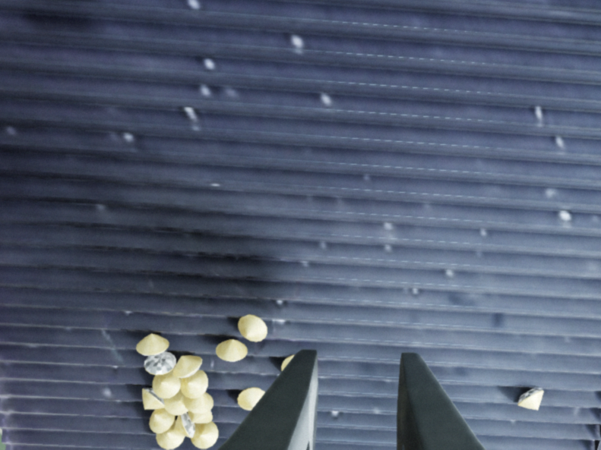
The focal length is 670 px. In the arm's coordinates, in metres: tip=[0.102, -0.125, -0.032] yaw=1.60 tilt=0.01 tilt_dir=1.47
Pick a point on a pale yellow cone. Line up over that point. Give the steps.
Pale yellow cone: at (258, 329)
Where the gripper would land: (360, 303)
Gap right in the image: about -0.020 m
Gap up in the image: about -0.005 m
Image right, in the arm's axes = (cos(yaw), sin(yaw)) = (cos(1.60), sin(1.60)) = (-0.029, 1.000)
Image up, in the arm's axes = (-sin(yaw), cos(yaw)) = (-1.000, -0.029)
Move = gap right * image right + gap up * image up = -0.020 * (-0.029, 1.000) + (-0.005) * (-1.000, -0.029) = (0.006, -0.020) m
New position = tip + move = (0.102, -0.125) + (0.006, -0.020) = (0.108, -0.145) m
Distance to move = sqrt(0.006^2 + (-0.020)^2) = 0.021 m
Lined up already (within 0.02 m)? 0.021 >= 0.02, so no
